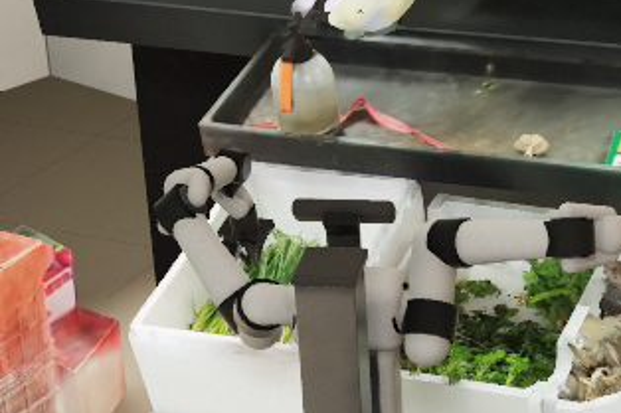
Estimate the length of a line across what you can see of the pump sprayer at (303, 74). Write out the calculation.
Real span ≈ 12.6 cm
Opposite edges: (271, 80), (332, 70)
Span in pixels = sqrt((332 - 271)^2 + (80 - 70)^2) = 62 px
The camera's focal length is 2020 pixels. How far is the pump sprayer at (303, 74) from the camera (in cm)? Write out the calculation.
Depth = focal length * real span / span in pixels = 2020 * 12.6 / 62 = 410.5 cm
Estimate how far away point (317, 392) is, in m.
3.41
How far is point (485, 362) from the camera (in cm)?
394.6
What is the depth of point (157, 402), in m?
4.08
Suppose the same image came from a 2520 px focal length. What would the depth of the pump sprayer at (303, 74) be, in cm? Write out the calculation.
Depth = focal length * real span / span in pixels = 2520 * 12.6 / 62 = 512.1 cm
